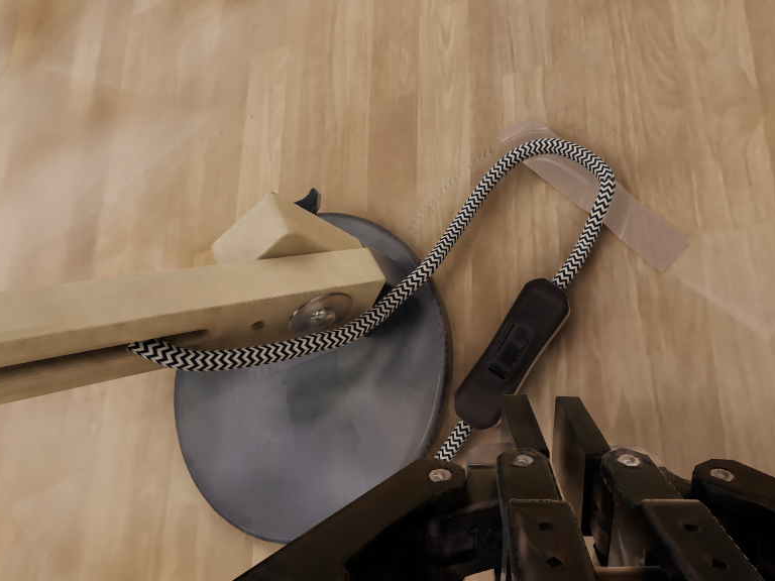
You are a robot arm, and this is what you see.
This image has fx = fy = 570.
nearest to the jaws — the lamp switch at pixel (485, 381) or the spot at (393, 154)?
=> The lamp switch at pixel (485, 381) is nearest.
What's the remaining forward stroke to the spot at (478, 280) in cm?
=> About 8.2 cm along the axis.
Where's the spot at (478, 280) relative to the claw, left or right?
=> I'd say left.
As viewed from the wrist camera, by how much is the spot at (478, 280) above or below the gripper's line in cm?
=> Move 2.8 cm up.
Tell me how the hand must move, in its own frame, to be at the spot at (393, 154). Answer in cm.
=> It's 5.1 cm left, 8.1 cm up and 12.9 cm forward.
